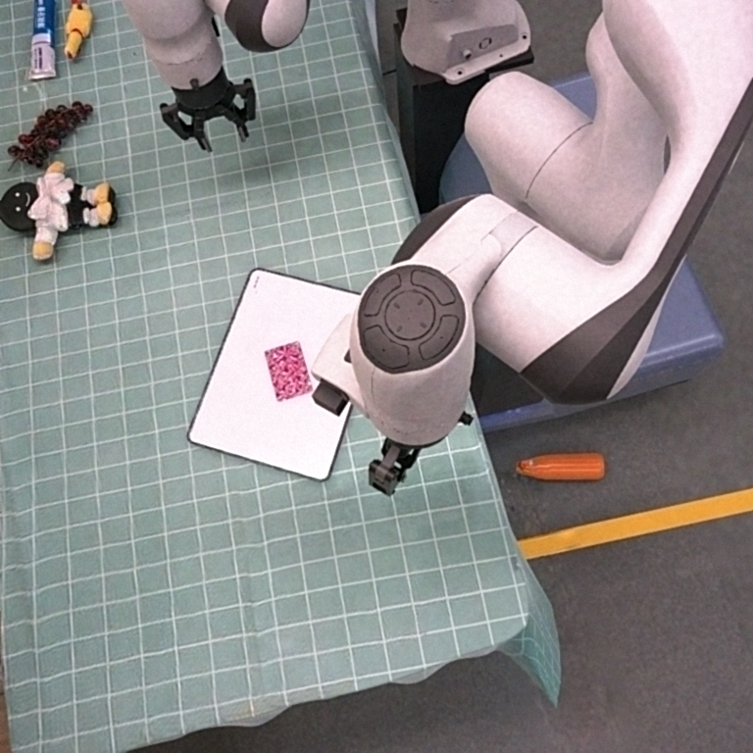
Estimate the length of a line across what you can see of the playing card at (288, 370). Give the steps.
True span ≈ 5.7 cm
Edges: (270, 376), (306, 366)
Apparent span = √((306 − 270)² + (376 − 366)²) = 37 px
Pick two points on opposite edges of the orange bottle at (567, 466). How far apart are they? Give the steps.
True span ≈ 20.5 cm
Edges: (515, 466), (603, 466)
Apparent span = 603 − 515 = 88 px
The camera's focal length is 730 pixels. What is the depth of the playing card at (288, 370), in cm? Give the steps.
Distance from the camera = focal length × true span ÷ apparent span = 730 × 5.7 ÷ 37 = 112.5 cm
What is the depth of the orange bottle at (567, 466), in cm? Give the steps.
Distance from the camera = focal length × true span ÷ apparent span = 730 × 20.5 ÷ 88 = 170.1 cm
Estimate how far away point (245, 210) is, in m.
1.214
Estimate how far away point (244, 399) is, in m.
1.106
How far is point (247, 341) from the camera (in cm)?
113.5
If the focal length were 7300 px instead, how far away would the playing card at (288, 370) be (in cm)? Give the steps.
Distance from the camera = focal length × true span ÷ apparent span = 7300 × 5.7 ÷ 37 = 1124.6 cm
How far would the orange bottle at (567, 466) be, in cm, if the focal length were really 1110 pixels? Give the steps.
Distance from the camera = focal length × true span ÷ apparent span = 1110 × 20.5 ÷ 88 = 258.6 cm
